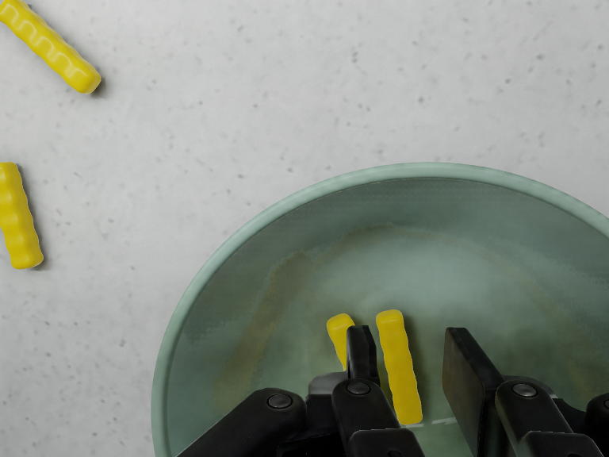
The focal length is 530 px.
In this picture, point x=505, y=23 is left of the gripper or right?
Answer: My answer: right.
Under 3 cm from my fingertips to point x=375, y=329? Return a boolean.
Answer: False
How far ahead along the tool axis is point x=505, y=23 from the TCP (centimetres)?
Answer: 7.5 cm along the approach axis.
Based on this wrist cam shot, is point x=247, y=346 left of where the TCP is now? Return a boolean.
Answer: True
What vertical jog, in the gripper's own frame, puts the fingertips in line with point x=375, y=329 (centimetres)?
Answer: It's 2.2 cm down.
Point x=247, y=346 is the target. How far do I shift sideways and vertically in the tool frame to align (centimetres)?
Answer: Shift 5.5 cm left and 1.9 cm down.
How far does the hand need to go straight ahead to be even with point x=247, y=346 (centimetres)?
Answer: 4.3 cm or so.
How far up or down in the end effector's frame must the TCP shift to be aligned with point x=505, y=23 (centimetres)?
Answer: You'd move 10.8 cm up.
